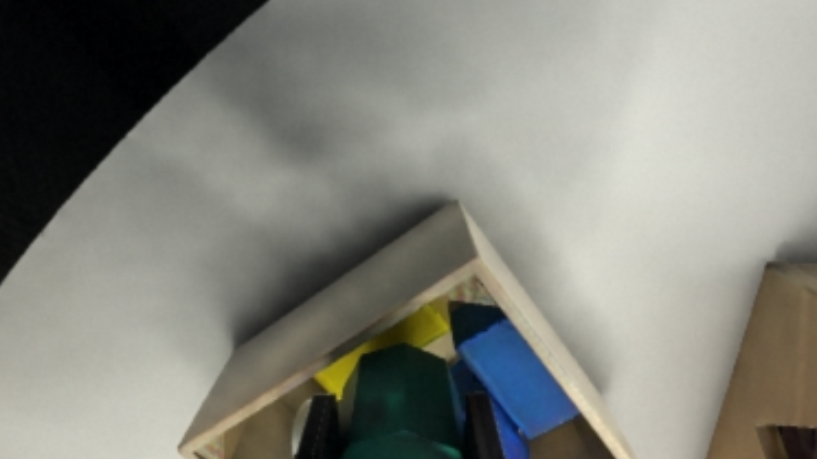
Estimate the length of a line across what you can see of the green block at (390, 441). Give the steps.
True size ~ 3.6 cm
Edges: (336, 441), (465, 441)
Apparent size = 465 - 336 = 129 px
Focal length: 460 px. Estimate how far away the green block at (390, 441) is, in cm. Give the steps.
Depth = focal length * true size / apparent size = 460 * 3.6 / 129 = 12.8 cm
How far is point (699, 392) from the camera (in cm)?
23.1
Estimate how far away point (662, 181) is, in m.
0.192
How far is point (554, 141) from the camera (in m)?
0.187
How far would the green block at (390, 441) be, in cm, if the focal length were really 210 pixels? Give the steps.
Depth = focal length * true size / apparent size = 210 * 3.6 / 129 = 5.9 cm
